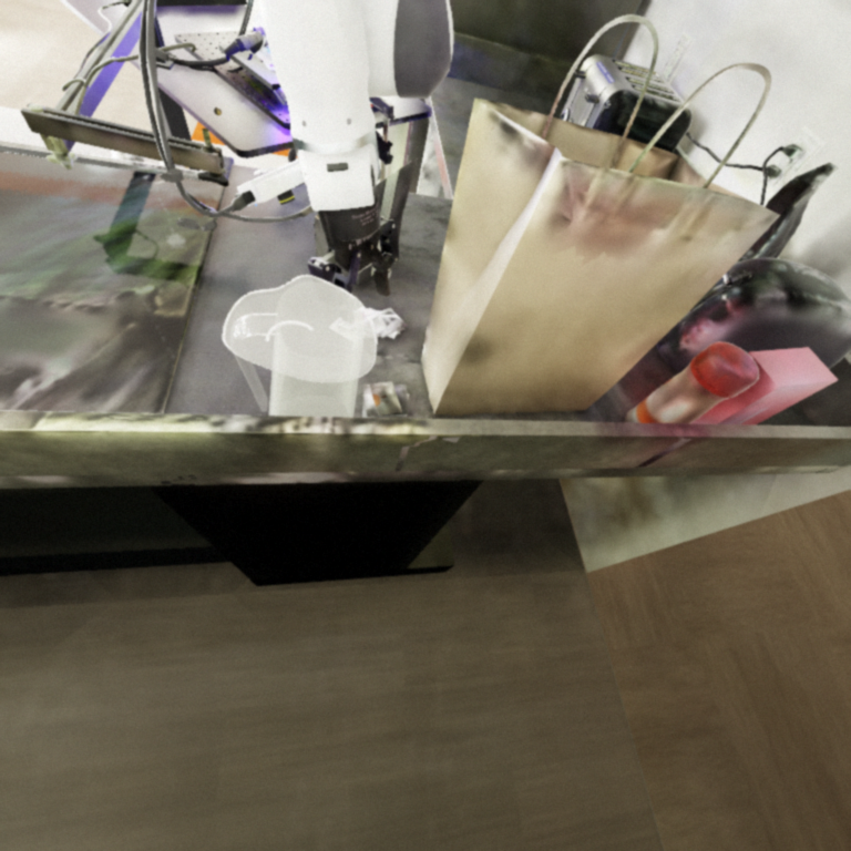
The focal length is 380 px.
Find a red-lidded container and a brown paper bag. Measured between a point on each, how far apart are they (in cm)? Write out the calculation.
Red-lidded container: at (732, 369), depth ≈ 47.2 cm
Brown paper bag: at (575, 238), depth ≈ 35.6 cm
Offset across the image ≈ 26.1 cm
Depth offset = 47.2 - 35.6 = 11.6 cm
Total distance = √(offset across the image² + depth offset²) = √(26.1² + 11.6²) = 28.6 cm
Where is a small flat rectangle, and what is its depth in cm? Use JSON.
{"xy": [385, 392], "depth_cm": 51.0}
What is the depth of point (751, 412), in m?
0.547
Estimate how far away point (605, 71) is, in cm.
97.1
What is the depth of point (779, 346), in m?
0.625
